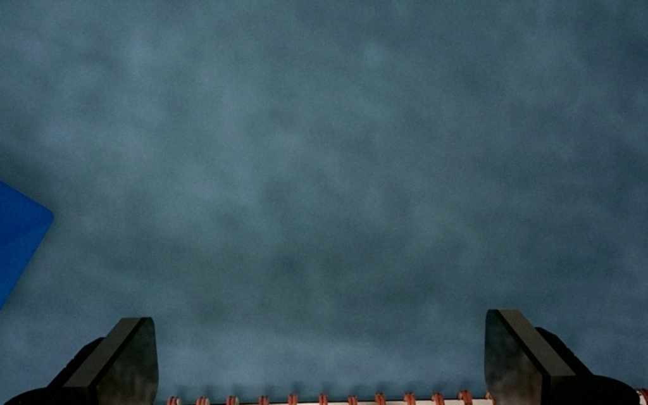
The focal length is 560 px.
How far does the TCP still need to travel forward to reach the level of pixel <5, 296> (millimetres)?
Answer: 6 mm.
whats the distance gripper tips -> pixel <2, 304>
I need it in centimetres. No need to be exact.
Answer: 9 cm.
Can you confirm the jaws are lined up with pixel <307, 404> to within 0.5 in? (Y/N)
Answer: N.
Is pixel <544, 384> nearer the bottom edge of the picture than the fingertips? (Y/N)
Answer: Y.
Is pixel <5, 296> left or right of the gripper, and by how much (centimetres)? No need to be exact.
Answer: Left by 9 cm.
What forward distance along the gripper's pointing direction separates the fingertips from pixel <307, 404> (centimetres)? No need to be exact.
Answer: 1 cm.
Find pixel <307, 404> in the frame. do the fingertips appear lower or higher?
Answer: Higher.
